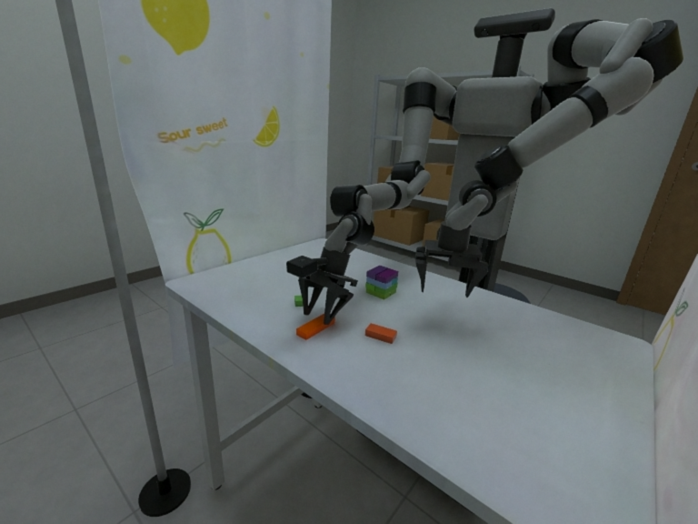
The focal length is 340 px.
### Which one's further back, the orange block at (304, 332) or the spot at pixel (425, 515)?
spot at pixel (425, 515)

### Please tell me the depth of the spot at pixel (106, 188) as seen from the camera. [centimetres]
74.9

### So how far is the spot at pixel (106, 188) from the spot at pixel (196, 317)? [centimetres]
36.1

### Depth estimate for the spot at pixel (196, 317), please. [centimetres]
88.6

### How far are the spot at pixel (78, 72) and the orange block at (304, 332) from each other? [centimetres]
66.6

### What's the camera depth reading for the spot at pixel (474, 342)? [centimetres]
68.7

### The spot at pixel (329, 477) is how far from the camera? [centimetres]
118.4

